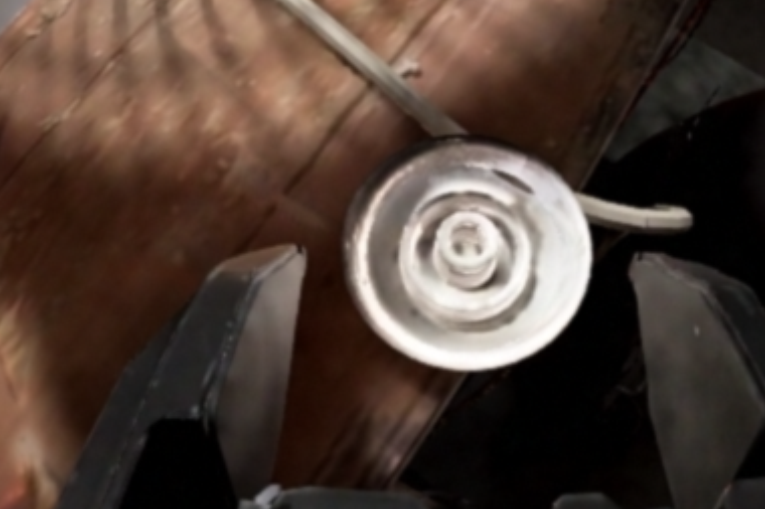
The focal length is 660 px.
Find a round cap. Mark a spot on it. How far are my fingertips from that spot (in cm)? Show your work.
Where the fingertips would meet: pixel (469, 258), depth ~ 11.3 cm
Round cap: pixel (445, 266), depth ~ 11.7 cm
Forward = object depth - fingertip depth = 11.7 - 11.3 = 0.4 cm
Right of the fingertips ~ -0.4 cm
Down from the fingertips ~ 0.2 cm
Straight-line distance = sqrt(forward**2 + right**2 + down**2) = sqrt(0.4**2 + (-0.4)**2 + 0.2**2) = 0.6 cm
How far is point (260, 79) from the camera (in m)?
0.147
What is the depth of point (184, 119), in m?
0.142
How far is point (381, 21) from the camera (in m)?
0.154
